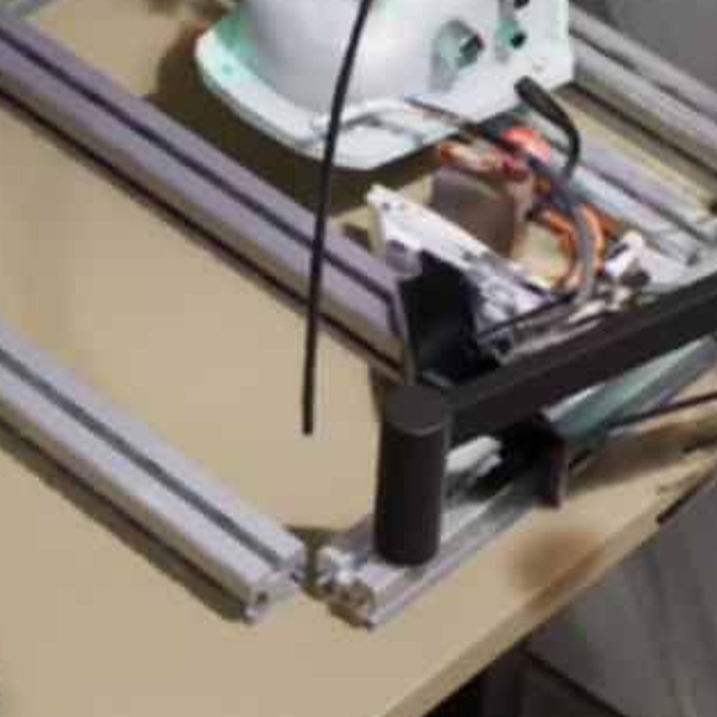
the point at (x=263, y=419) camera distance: 186 centimeters.
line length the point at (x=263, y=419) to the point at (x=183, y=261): 13 centimeters.
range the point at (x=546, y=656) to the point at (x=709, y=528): 27 centimeters.
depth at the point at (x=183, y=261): 195 centimeters.
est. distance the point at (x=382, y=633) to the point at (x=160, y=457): 15 centimeters.
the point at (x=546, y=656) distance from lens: 273 centimeters.
